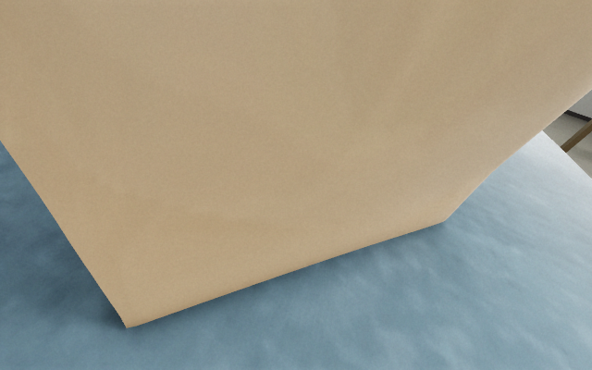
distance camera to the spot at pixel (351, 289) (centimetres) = 13.5
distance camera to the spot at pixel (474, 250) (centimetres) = 18.3
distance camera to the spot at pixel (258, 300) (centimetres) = 11.9
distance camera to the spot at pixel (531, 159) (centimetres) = 36.1
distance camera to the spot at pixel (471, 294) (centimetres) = 15.2
